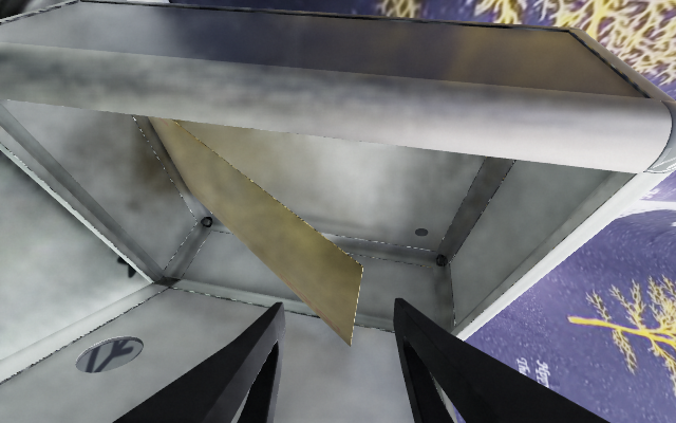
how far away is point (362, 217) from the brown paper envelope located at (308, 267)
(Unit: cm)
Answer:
12.6 cm
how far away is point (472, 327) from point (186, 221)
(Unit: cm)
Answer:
27.8 cm
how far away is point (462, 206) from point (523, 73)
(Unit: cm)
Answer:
14.4 cm
